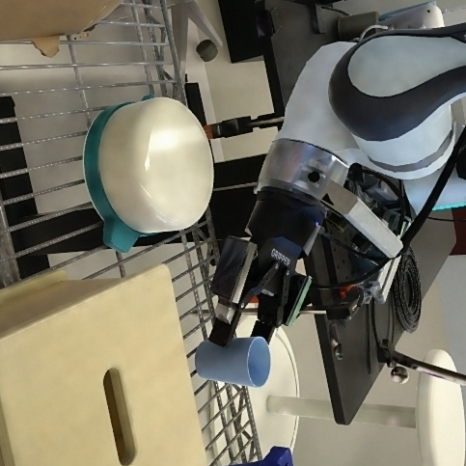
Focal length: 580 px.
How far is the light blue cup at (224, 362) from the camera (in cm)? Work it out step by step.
Actual size ≈ 7.8 cm
Endpoints: (194, 362), (271, 362)
Size in pixels = 271 - 194 = 77 px
Distance from the camera = focal length · actual size / size in pixels = 580 · 7.8 / 77 = 58.8 cm
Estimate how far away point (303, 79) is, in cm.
64.0
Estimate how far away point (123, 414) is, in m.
0.356
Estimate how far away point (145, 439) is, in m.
0.363
